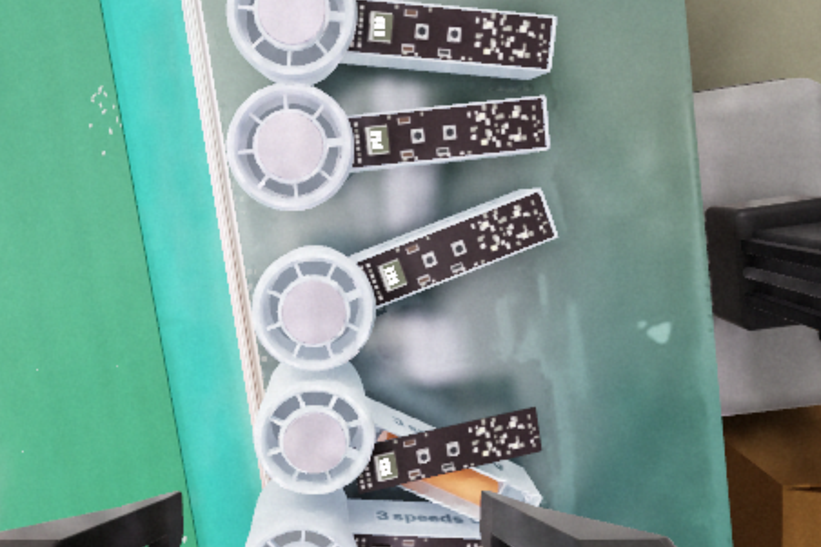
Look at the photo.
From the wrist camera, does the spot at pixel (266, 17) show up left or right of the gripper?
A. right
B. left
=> B
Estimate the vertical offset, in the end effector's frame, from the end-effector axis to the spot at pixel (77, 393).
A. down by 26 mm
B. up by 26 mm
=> A
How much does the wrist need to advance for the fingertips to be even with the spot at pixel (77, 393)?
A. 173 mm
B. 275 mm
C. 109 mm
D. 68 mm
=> A
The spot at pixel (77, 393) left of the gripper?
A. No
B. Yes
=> B
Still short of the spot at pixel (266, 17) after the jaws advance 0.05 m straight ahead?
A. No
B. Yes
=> B
